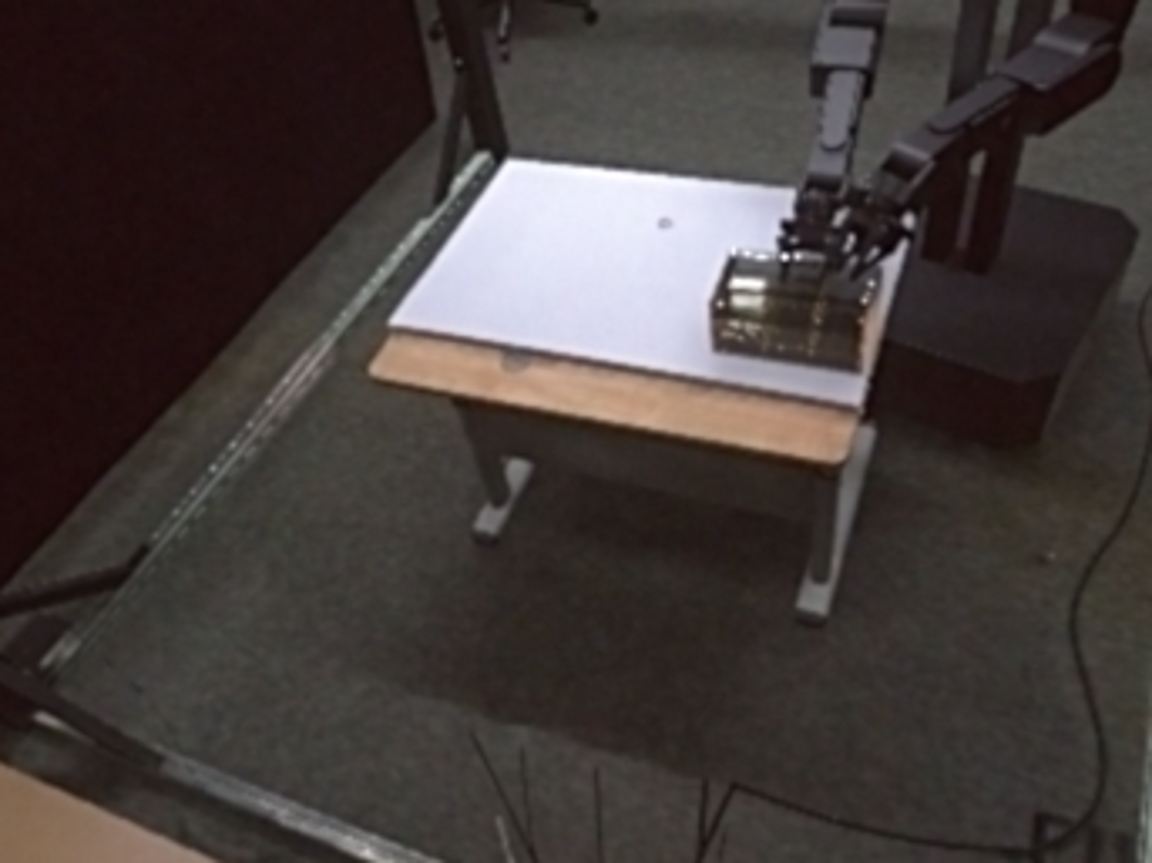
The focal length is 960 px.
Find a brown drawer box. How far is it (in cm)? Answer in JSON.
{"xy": [787, 320], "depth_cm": 139.9}
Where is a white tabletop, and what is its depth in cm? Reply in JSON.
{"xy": [609, 270], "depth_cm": 167.1}
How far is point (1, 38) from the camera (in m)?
1.698
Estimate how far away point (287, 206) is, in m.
2.515
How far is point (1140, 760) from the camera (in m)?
1.605
